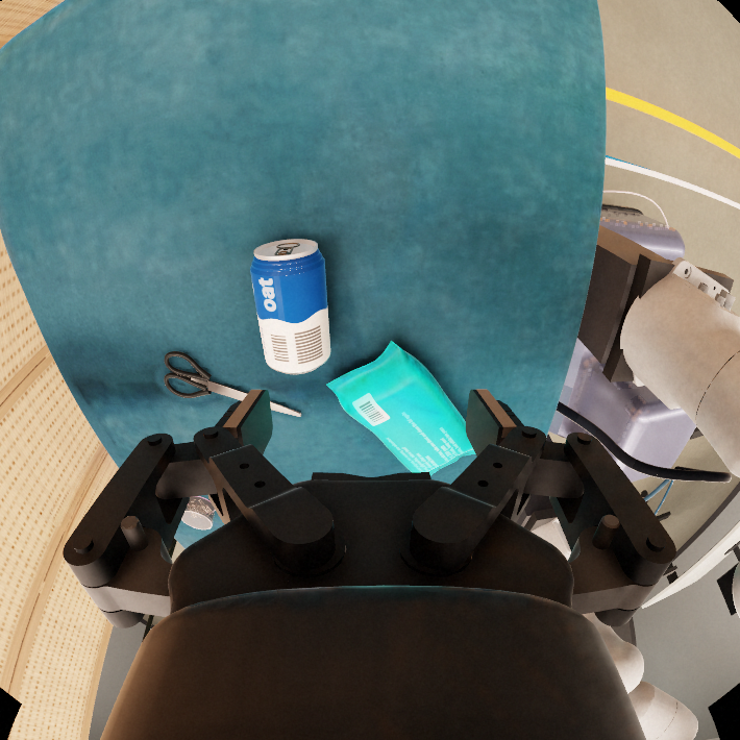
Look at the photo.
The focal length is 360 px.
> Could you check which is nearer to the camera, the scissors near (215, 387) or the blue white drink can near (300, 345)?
the blue white drink can
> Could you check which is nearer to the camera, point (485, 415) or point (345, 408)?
point (485, 415)
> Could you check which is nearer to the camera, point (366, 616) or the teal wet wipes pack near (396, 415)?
point (366, 616)
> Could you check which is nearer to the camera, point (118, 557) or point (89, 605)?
point (118, 557)
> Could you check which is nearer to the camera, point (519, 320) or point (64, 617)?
point (519, 320)
